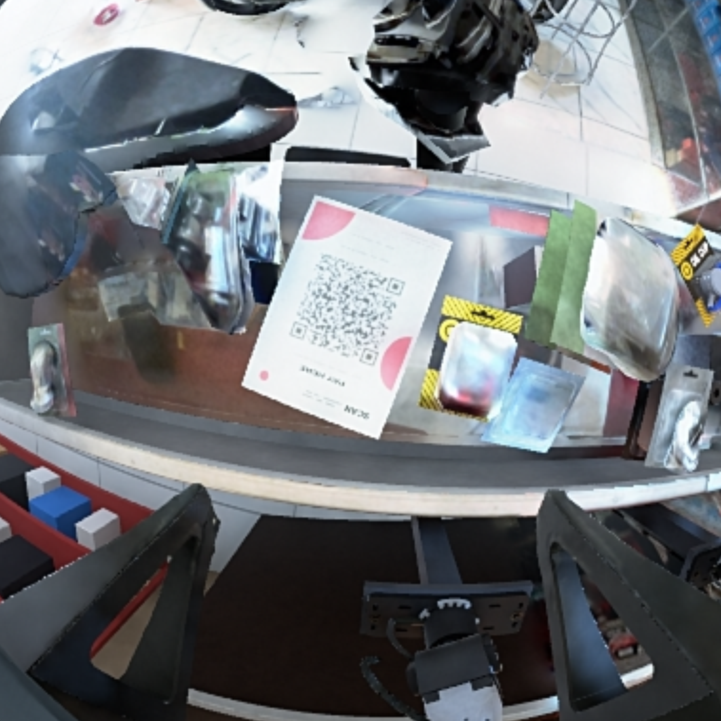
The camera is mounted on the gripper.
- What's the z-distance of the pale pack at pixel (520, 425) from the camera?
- 36.3 centimeters.
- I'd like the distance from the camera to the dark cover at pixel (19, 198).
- 37.0 centimeters.
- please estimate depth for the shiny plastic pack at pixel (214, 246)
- 34.3 centimeters.
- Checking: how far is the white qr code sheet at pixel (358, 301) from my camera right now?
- 38.5 centimeters.
